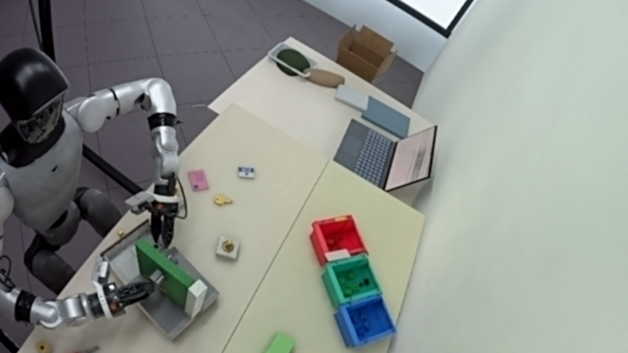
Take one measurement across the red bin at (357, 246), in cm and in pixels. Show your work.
Real span ≈ 14.2 cm
Opposite edges: (312, 245), (360, 234)
Apparent span = √((360 − 312)² + (245 − 234)²) = 49 px
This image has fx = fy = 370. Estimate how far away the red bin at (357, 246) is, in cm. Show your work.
Distance = focal length × real span ÷ apparent span = 370 × 14.2 ÷ 49 = 107.2 cm
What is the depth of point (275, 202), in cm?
104.6
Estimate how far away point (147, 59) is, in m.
2.179
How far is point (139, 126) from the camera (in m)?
1.859
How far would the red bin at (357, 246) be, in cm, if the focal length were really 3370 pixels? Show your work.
Distance = focal length × real span ÷ apparent span = 3370 × 14.2 ÷ 49 = 976.6 cm
